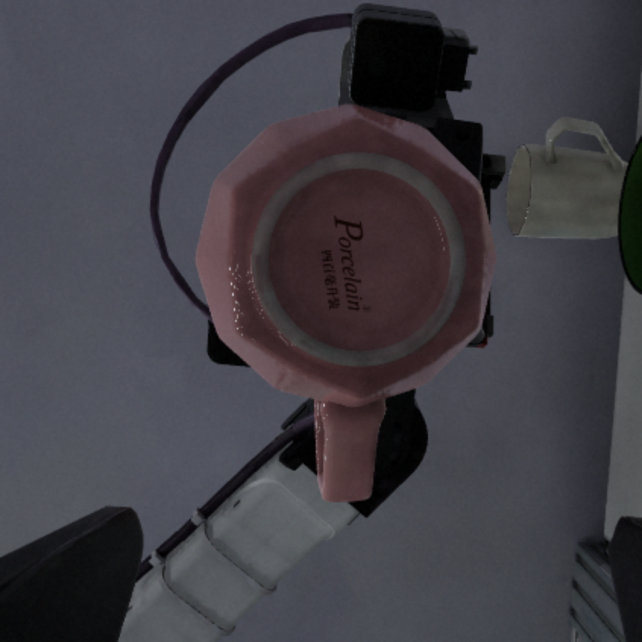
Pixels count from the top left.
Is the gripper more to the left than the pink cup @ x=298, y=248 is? No.
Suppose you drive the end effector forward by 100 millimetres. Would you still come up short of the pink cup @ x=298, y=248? No.
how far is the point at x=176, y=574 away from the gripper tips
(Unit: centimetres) 34.8 centimetres.
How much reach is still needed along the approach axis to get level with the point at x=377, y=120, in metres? 0.089 metres.
